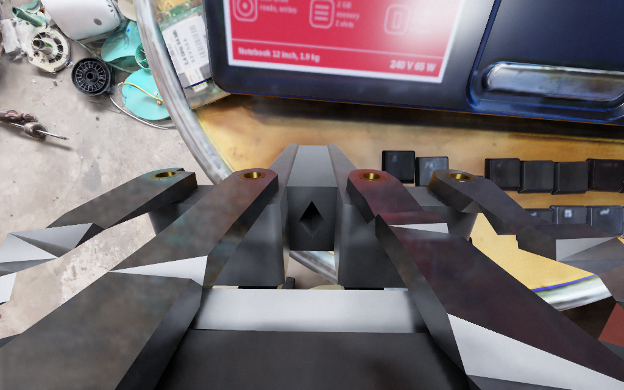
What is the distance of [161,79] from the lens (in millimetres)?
109

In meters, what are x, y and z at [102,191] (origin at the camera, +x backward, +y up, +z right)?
(-0.666, 0.012, -0.646)

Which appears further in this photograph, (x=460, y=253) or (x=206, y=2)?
(x=206, y=2)

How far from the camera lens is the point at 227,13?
0.078 metres

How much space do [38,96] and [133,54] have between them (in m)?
0.346

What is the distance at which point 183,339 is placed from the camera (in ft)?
0.067

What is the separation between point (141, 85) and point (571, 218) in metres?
0.871

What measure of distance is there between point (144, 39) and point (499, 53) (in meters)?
0.160

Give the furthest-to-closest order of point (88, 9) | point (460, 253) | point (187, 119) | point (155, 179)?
1. point (88, 9)
2. point (187, 119)
3. point (155, 179)
4. point (460, 253)

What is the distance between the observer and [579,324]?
2.167ft

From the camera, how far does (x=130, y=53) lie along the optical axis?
0.615m

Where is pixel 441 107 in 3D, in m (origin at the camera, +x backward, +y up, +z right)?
(-0.091, 0.037, 0.054)

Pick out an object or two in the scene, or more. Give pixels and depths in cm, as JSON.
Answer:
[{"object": "black round fan cover", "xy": [87, 76], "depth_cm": 63.0}, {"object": "black keycap", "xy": [534, 179], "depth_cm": 11.4}]

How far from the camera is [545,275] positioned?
11.9 cm

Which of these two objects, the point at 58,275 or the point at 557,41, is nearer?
the point at 557,41

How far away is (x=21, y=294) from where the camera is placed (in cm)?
68.3

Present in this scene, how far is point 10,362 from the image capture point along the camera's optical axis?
14mm

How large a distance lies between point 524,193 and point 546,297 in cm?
5.6
